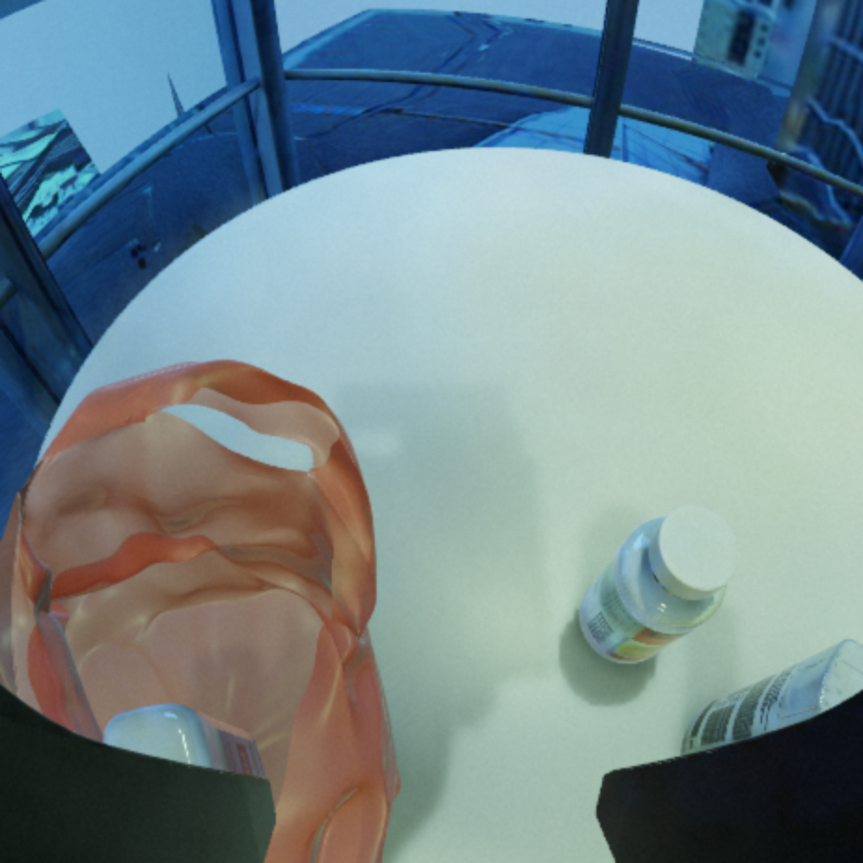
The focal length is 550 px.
**Question:** Required end-effector translation to the spot at pixel <142, 351>? Round it.
**Answer:** The TCP reaches the spot at pixel <142, 351> after a tool-frame translation of 9 in to the left, 4 in up and 13 in forward.

**Question:** Required end-effector translation to the spot at pixel <358, 336>? Round it.
**Answer:** The TCP reaches the spot at pixel <358, 336> after a tool-frame translation of 2 in to the left, 5 in up and 13 in forward.

**Question:** how far forward along the gripper's axis is the spot at pixel <858, 539> relative to the finger tips
Round it.
**Answer:** Moving straight along its axis, the tool tip reaches the level of the spot at pixel <858, 539> after 8 in.

**Question:** left or right of the jaws: the spot at pixel <858, 539>
**Answer:** The side of the gripper that the spot at pixel <858, 539> is on is the right.

